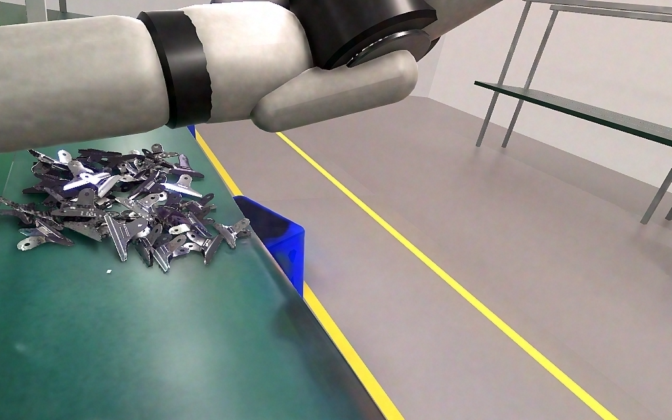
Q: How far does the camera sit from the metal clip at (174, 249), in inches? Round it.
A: about 22 inches
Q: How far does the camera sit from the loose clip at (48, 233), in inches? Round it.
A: about 21 inches
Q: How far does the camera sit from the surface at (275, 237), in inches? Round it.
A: about 46 inches
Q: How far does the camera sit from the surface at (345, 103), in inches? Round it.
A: about 10 inches
